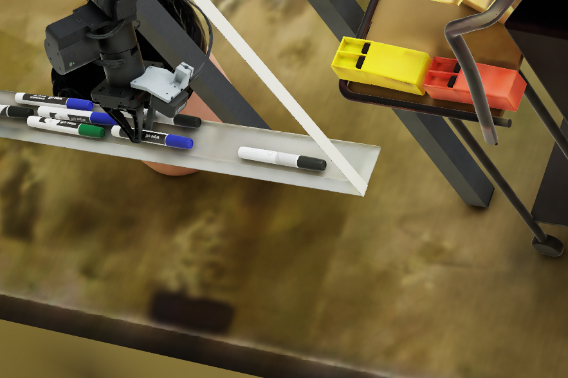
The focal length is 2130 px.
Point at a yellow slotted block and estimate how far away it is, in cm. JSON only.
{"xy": [355, 53], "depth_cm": 306.2}
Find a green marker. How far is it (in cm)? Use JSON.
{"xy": [35, 122], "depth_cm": 321.0}
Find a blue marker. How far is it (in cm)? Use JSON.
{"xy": [63, 101], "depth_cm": 320.4}
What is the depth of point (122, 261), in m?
4.065
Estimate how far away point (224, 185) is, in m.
4.049
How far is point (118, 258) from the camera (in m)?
4.074
